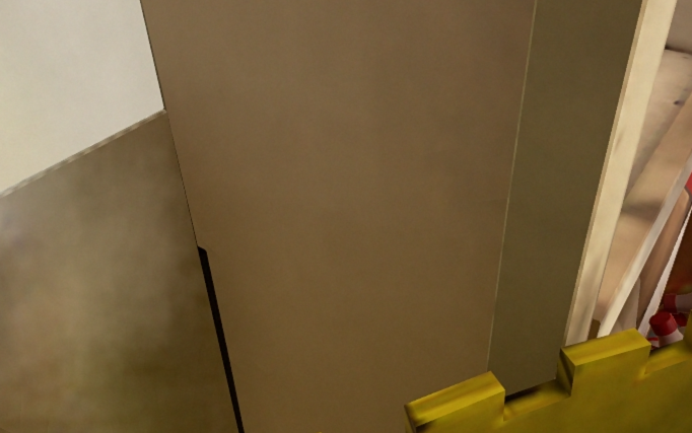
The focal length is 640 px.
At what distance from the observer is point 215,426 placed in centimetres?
54.3

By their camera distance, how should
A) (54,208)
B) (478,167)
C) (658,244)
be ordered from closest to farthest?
(478,167), (54,208), (658,244)

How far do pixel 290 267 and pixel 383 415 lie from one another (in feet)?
0.389

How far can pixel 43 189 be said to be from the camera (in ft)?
1.100

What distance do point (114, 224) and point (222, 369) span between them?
19.0cm

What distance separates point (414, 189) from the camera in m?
0.305

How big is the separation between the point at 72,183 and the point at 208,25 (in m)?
0.113

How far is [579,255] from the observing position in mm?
247

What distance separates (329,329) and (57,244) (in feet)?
0.553

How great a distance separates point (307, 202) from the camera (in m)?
0.358

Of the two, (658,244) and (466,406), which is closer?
(466,406)

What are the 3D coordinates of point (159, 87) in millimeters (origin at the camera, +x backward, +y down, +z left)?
(-391, -79, 114)

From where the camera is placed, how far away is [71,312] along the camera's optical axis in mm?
378

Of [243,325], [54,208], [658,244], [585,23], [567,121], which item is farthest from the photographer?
[658,244]

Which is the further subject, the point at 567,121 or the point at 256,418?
the point at 256,418

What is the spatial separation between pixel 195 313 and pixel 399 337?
0.567 feet

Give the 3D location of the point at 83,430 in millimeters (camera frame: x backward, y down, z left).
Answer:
(-418, 138, 170)

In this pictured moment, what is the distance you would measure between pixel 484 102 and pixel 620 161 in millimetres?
56

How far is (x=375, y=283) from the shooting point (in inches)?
14.14

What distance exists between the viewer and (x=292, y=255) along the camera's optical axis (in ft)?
1.292

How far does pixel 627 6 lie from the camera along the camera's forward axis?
0.190m

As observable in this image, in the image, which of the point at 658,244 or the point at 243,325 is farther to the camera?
the point at 658,244

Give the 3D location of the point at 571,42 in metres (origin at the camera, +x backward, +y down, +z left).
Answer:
(-0.205, -0.056, -0.073)
